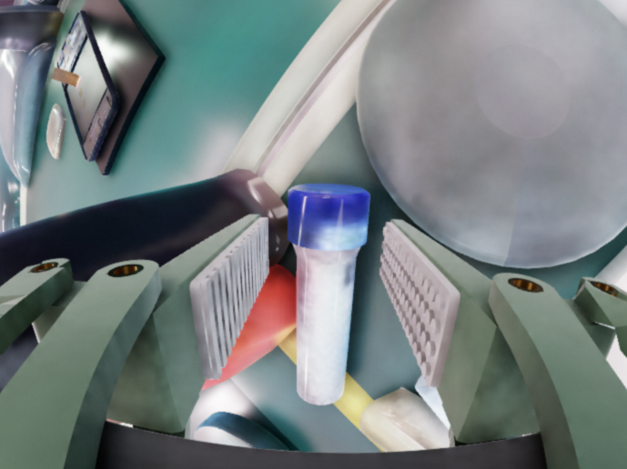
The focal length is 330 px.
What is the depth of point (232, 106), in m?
0.161
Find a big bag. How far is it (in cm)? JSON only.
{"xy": [21, 73], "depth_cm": 22.9}
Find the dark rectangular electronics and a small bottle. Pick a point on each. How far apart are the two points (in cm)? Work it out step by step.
Dark rectangular electronics: pixel (96, 114), depth: about 20.3 cm
Small bottle: pixel (326, 294), depth: about 13.7 cm
Gap in the image plane: about 23.9 cm
Depth gap = 20.3 - 13.7 = 6.6 cm
Distance = sqrt(gap in the image plane^2 + depth gap^2) = sqrt(23.9^2 + 6.6^2) = 24.8 cm
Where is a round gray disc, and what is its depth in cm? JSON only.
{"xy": [536, 168], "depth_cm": 8.6}
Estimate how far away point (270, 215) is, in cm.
16.2
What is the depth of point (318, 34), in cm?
12.5
